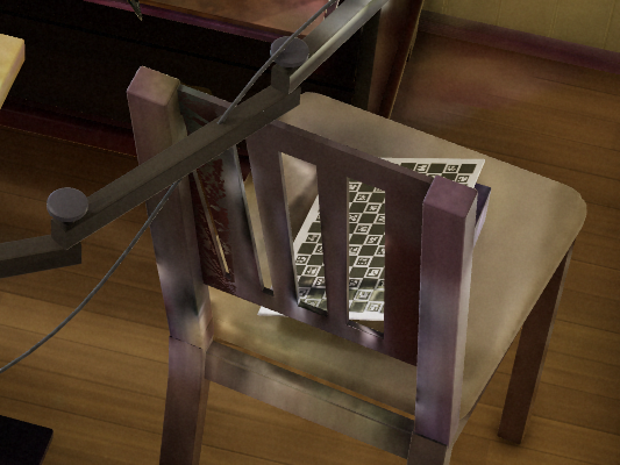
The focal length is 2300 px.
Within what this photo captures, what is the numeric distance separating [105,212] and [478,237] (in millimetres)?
801

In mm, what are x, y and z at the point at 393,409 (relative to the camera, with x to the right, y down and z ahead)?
(112, 237, 3080)

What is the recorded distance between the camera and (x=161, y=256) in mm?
2386

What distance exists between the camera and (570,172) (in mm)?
3383

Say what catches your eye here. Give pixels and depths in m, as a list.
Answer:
- chair (458,349): 2.299 m

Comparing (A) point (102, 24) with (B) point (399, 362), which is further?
(A) point (102, 24)

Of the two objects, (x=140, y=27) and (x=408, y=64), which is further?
(x=408, y=64)

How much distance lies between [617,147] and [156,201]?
1301 millimetres

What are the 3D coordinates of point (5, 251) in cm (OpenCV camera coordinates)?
(-25.7, 1.6, 194.2)

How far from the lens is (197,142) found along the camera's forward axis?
2007mm

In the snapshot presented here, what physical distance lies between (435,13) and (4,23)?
0.80 metres

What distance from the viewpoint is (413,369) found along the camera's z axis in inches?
99.72

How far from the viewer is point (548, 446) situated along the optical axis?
10.037ft

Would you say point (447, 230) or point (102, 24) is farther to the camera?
point (102, 24)

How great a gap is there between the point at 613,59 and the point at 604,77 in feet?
0.10

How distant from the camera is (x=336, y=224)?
7.238 feet

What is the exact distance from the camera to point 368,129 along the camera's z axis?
2761 mm

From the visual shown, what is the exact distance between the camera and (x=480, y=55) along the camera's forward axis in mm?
3527
